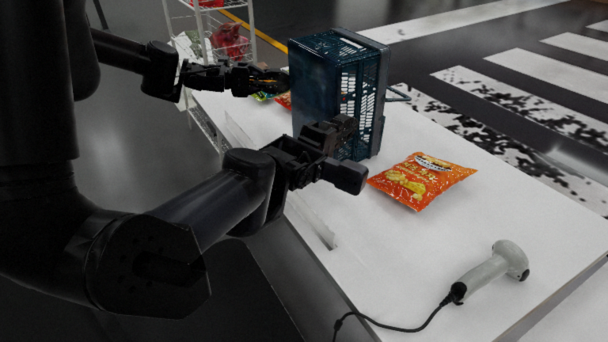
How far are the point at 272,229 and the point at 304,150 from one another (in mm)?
1188

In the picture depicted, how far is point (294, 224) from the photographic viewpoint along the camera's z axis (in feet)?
2.55

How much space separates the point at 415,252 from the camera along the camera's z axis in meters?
0.71

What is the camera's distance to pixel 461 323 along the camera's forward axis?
59.2 centimetres

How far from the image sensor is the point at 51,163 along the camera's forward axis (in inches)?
9.69

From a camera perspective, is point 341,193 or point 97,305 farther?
point 341,193

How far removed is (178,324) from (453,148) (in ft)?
3.11

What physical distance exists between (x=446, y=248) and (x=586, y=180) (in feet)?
6.13

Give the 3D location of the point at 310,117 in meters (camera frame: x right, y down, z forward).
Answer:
(0.017, -0.136, 0.891)

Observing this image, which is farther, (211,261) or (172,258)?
(211,261)

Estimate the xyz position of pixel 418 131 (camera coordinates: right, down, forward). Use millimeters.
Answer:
(349, -120, 1069)

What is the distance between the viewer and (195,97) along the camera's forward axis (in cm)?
128.2

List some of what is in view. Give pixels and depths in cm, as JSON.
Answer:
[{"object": "grey scanner", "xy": [518, 264], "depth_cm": 60.3}, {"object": "dark blue crate", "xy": [310, 75], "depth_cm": 81.8}, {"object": "red bag", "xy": [217, 40], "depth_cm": 188.4}, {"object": "white wire rack", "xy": [251, 24], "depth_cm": 169.1}, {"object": "orange snack bag", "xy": [424, 172], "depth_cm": 83.1}]

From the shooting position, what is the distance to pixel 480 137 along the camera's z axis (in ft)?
7.85

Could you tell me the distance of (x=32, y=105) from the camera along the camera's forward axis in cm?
22.8

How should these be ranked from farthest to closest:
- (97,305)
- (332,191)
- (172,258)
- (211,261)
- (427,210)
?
(211,261) > (332,191) > (427,210) > (172,258) > (97,305)

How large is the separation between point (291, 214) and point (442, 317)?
0.37 metres

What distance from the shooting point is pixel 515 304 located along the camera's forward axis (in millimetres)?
617
